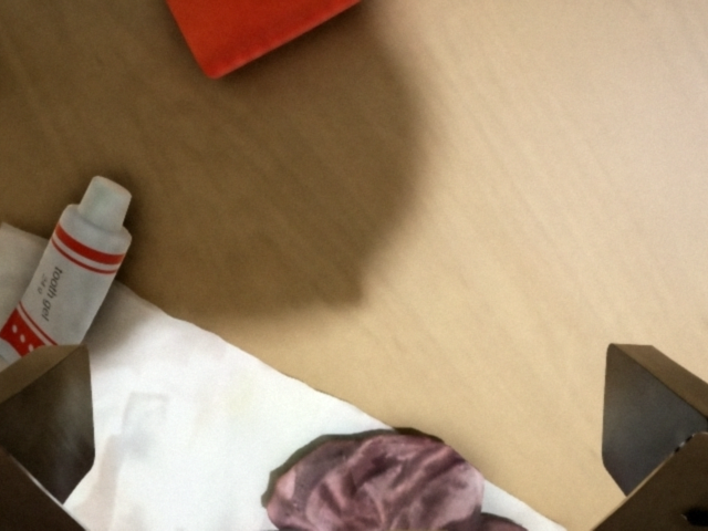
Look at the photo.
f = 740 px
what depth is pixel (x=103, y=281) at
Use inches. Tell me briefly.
10.4 in from the camera.
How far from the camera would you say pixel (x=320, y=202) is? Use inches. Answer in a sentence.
Pixel (x=320, y=202) sits about 10.5 in away.
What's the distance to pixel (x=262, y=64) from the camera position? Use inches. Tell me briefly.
About 10.2 in from the camera.
